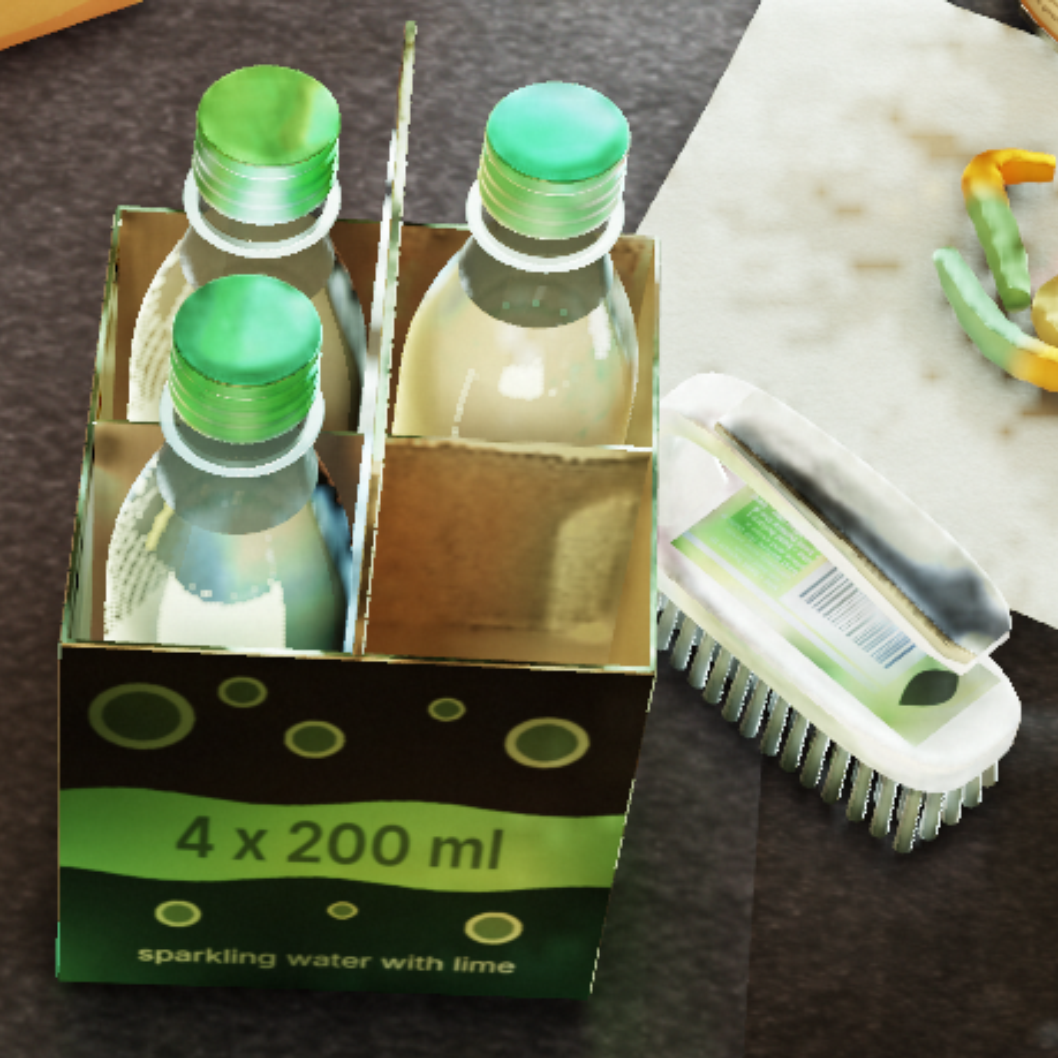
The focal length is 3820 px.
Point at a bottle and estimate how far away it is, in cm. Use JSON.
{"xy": [529, 141], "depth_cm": 69.9}
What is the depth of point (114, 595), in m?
0.717
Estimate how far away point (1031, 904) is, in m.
0.810
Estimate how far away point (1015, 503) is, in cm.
86.8
